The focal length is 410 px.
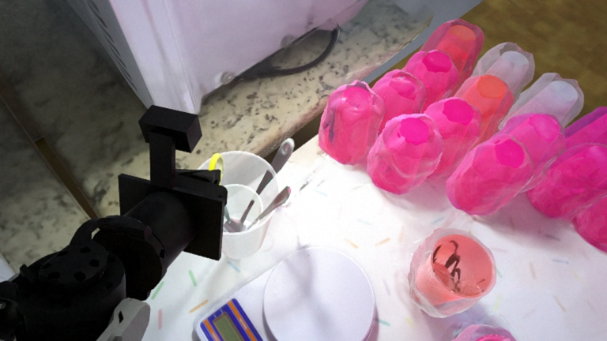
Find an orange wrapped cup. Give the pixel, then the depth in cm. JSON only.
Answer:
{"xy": [446, 261], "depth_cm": 54.2}

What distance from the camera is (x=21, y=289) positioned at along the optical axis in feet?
0.804

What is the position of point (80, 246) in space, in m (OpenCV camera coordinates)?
(-0.148, 0.051, 0.270)

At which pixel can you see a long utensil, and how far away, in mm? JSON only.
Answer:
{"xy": [277, 162], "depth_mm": 488}

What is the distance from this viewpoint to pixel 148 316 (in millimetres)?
278

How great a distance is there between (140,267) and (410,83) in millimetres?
445

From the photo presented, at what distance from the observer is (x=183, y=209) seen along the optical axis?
1.177ft

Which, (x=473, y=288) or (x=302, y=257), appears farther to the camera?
(x=302, y=257)

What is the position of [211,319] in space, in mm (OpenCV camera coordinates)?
(-117, 190, 520)

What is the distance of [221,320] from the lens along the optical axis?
0.519 meters

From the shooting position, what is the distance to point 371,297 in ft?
1.727

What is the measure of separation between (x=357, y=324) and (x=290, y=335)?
0.085 m

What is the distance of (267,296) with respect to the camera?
0.516 meters

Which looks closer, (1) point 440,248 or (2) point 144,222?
(2) point 144,222

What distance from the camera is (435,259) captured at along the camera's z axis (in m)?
0.541

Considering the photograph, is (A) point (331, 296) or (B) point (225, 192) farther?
(A) point (331, 296)

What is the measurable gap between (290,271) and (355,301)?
0.091 m

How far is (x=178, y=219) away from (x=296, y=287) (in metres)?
0.230

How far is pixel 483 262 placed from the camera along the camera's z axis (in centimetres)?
48.7
